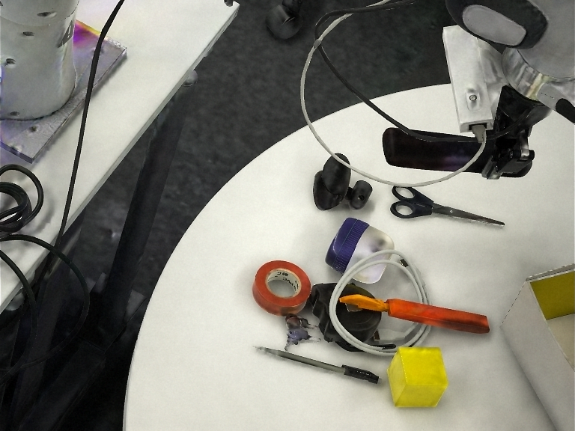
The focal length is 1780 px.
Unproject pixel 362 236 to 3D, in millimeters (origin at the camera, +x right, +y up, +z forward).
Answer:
(88, -25, 2079)

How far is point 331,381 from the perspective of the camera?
1996 mm

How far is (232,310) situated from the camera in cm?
202.4

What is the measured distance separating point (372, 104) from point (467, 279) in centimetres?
27.7

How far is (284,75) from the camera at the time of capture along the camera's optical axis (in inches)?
128.27

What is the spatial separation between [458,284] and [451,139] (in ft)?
0.734

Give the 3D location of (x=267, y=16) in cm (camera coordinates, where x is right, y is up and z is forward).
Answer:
(-3.7, 36.9, 329.3)

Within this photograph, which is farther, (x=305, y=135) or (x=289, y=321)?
(x=305, y=135)

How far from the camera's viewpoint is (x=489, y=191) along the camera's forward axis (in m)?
2.233

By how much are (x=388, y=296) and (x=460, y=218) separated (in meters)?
0.164

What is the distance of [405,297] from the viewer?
2.096 metres

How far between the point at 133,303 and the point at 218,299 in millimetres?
772

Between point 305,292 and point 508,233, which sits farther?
point 508,233

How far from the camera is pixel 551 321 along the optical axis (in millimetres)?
2125

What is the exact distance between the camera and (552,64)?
1.915m

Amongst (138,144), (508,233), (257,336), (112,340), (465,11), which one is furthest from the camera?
(138,144)

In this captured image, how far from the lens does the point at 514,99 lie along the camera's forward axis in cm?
198.7
